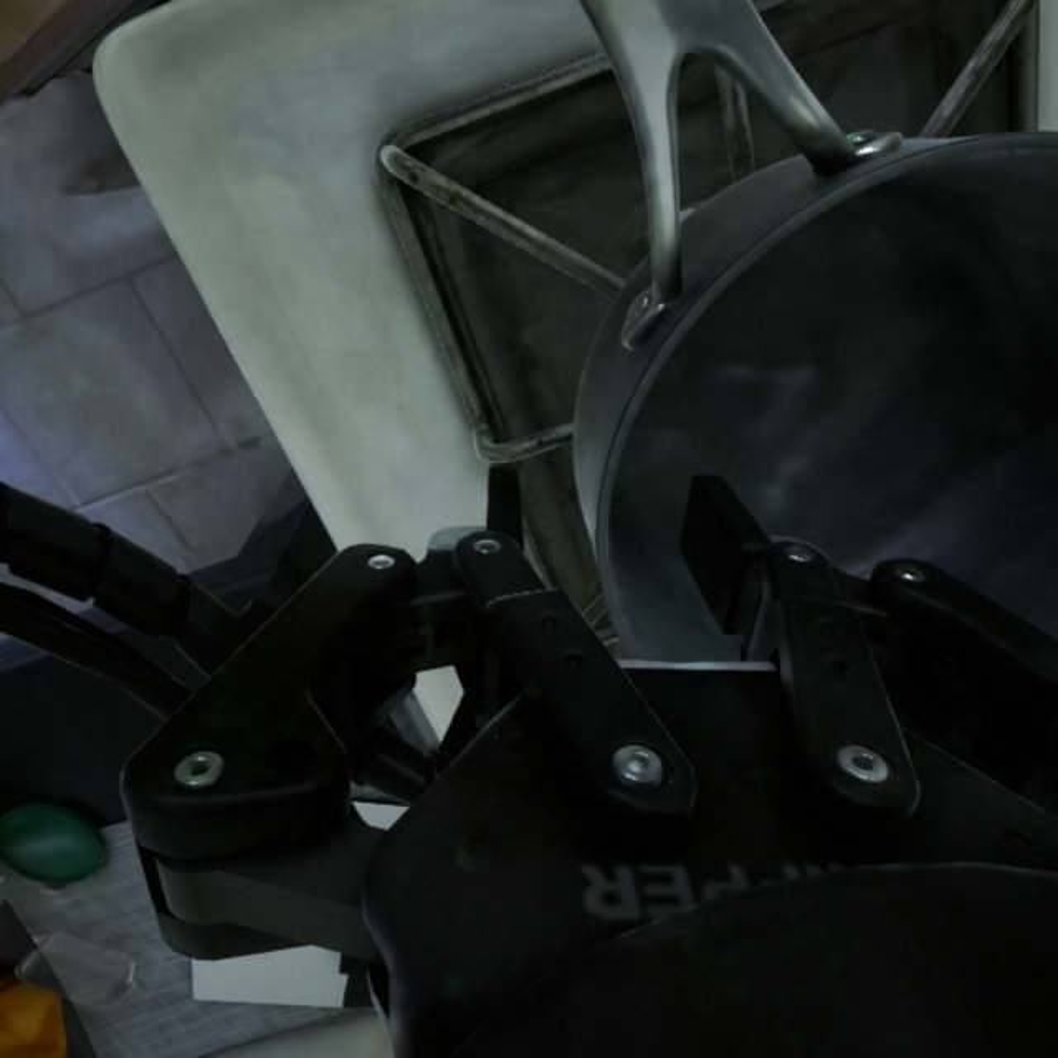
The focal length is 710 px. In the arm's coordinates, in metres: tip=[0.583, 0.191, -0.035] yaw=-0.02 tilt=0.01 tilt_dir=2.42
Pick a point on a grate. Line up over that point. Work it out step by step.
Grate: at (533, 238)
Spot straight below the gripper: (573, 428)
Error right in the picture ≈ -0.015 m
Error up in the picture ≈ 0.054 m
Picture right, in the arm's axes = (cos(yaw), sin(yaw)) = (cos(-0.02), sin(-0.02)) = (1.000, -0.020)
Picture up, in the arm's axes = (-sin(yaw), cos(yaw)) = (0.020, 1.000)
Move = error right × picture right + error up × picture up = -0.015 × (1.000, -0.020) + 0.054 × (0.020, 1.000) = (-0.014, 0.054) m
New position = tip + move = (0.583, 0.191) + (-0.014, 0.054) = (0.569, 0.245) m
Length of the move = √((-0.014)² + 0.054²) = 0.056 m
Lined up to begin with (within 0.02 m)? 0.056 ≥ 0.02, so no
